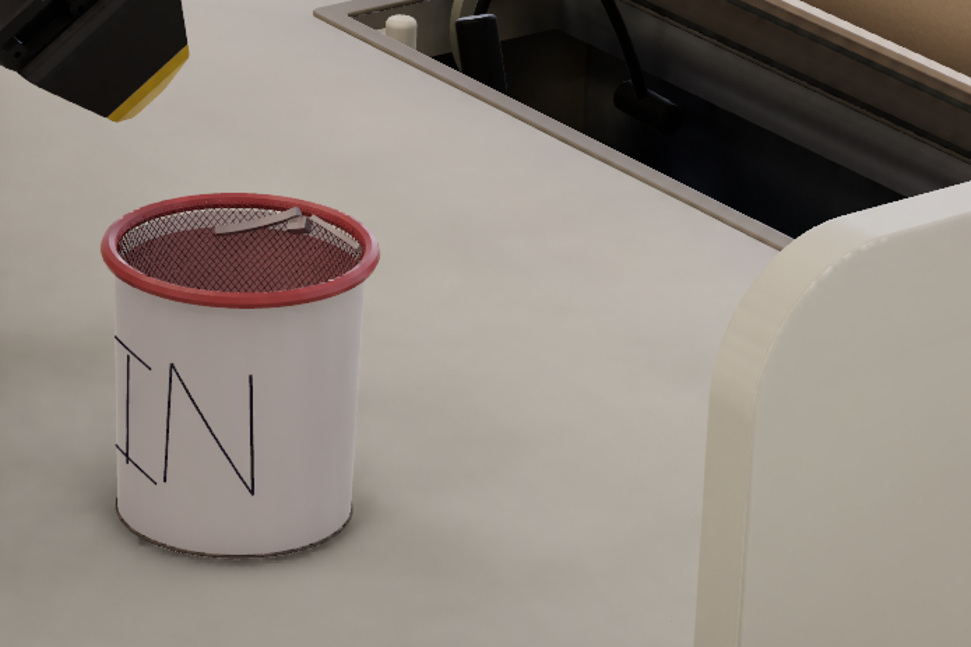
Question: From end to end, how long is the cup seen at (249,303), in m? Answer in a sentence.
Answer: The span of the cup seen at (249,303) along its longest direction is 0.13 m.

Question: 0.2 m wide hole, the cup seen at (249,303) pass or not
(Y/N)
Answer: Y

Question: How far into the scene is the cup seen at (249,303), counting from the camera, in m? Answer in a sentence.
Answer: Relative to the camera, the cup seen at (249,303) sits at a depth of 1.77 m.

